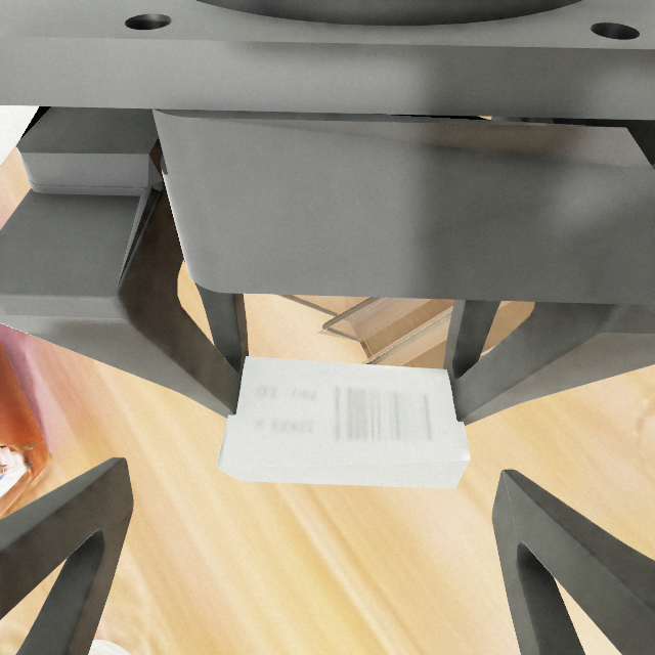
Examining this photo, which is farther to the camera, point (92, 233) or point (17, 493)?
point (17, 493)

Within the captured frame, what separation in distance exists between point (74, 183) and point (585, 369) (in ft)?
0.269

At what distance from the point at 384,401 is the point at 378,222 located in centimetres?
7.8

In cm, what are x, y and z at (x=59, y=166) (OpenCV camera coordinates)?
(-3.8, -2.3, 7.4)

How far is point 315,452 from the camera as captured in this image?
117 millimetres

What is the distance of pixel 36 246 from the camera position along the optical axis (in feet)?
0.228

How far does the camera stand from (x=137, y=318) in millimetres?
69

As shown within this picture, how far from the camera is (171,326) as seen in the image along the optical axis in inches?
3.20

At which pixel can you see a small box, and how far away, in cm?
(374, 419), 12.3 cm

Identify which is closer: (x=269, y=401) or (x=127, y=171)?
(x=127, y=171)

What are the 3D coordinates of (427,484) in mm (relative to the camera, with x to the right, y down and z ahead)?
(24, 37, 123)

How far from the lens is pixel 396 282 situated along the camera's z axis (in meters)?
0.060

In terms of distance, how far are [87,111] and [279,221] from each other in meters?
0.048

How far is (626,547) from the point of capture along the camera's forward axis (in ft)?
0.250

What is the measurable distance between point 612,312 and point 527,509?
0.158 ft

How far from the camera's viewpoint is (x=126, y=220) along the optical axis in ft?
0.240

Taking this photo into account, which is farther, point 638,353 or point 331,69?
point 638,353

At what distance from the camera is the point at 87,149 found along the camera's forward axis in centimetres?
7.3
